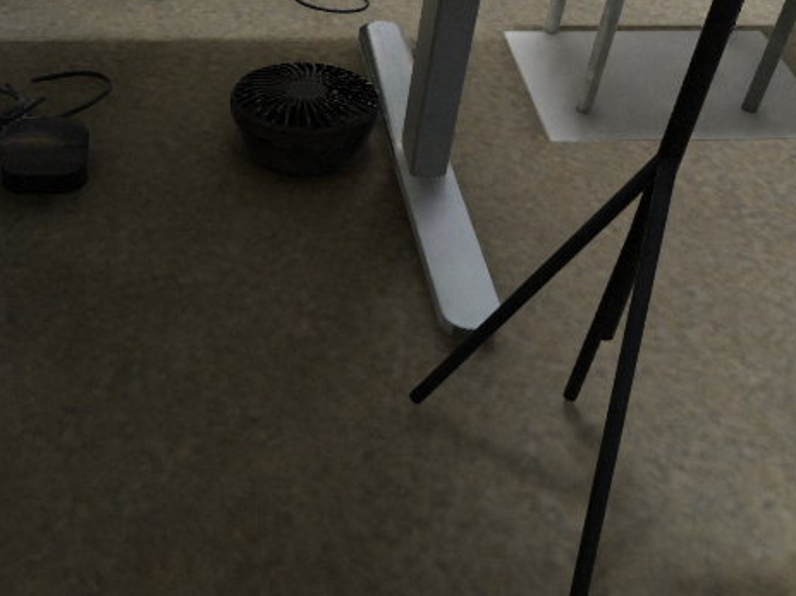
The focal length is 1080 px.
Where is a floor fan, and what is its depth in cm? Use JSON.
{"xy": [303, 119], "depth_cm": 147.5}
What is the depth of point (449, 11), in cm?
125.9
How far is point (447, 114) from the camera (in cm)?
136.1
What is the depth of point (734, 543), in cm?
107.8
